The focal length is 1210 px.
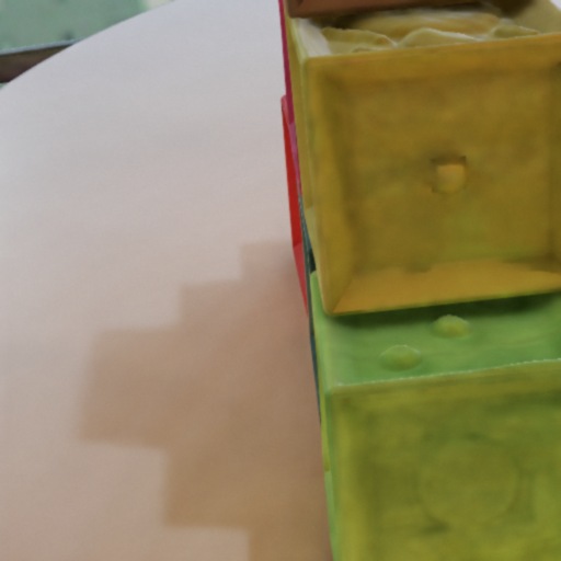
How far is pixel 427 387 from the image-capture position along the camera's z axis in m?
0.22

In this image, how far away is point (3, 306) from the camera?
38.8 cm

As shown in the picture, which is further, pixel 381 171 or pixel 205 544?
pixel 205 544

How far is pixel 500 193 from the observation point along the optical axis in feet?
0.78

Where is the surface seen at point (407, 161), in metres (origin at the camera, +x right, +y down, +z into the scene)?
(0.025, -0.023, 0.236)

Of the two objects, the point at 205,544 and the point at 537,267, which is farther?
the point at 205,544

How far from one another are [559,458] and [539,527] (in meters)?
0.01

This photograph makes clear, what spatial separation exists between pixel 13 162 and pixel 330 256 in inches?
11.90

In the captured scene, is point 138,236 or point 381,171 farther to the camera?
point 138,236

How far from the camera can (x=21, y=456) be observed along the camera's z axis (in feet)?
1.01

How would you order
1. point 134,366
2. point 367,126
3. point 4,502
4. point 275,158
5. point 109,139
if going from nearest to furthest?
point 367,126
point 4,502
point 134,366
point 275,158
point 109,139

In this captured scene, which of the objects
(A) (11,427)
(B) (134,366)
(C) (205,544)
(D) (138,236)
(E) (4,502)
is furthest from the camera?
(D) (138,236)

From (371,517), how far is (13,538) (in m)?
0.09

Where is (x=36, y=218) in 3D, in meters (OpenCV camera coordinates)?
(-0.091, -0.023, 0.453)

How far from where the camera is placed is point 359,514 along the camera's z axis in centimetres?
23.1

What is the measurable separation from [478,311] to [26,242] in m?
0.23

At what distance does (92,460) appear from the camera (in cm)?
30.4

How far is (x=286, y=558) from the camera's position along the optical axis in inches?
10.35

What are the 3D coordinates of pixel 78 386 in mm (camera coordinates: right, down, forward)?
(-56, 29, 338)

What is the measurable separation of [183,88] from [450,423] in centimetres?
38.7

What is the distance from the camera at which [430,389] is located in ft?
0.72

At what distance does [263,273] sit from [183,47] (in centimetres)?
29.2

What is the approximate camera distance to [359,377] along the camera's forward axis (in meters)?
0.23
